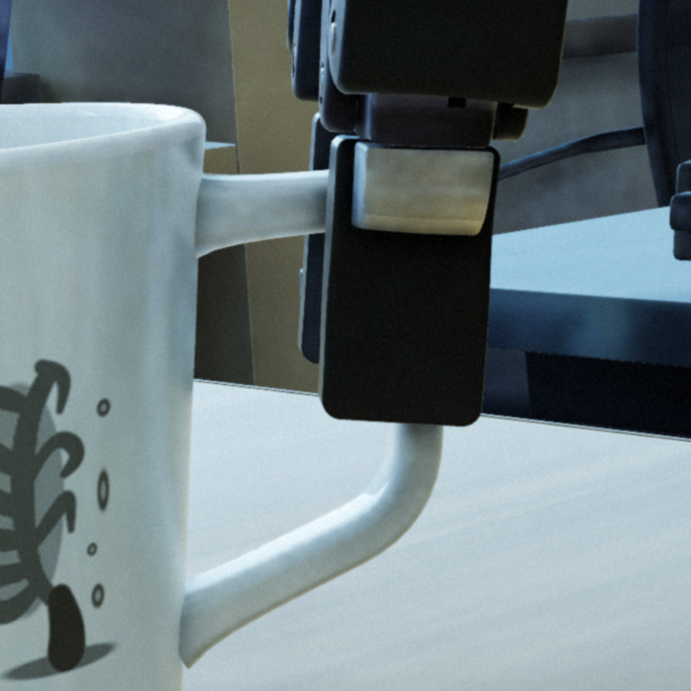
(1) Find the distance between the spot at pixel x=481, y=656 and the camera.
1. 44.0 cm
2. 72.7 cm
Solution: 1.
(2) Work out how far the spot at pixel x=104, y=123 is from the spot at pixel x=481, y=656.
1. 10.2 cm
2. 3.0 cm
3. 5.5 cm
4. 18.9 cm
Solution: 1.
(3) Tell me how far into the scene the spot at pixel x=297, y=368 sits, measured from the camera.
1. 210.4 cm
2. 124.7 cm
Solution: 1.
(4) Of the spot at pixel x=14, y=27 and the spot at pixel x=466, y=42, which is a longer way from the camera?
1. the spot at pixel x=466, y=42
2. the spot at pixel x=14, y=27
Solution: 2.
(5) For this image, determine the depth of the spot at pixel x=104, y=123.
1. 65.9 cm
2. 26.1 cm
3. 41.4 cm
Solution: 3.
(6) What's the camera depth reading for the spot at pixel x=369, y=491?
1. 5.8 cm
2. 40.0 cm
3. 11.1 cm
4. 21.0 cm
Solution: 2.
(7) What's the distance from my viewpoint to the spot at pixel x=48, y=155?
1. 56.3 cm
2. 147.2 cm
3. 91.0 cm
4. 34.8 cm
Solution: 4.
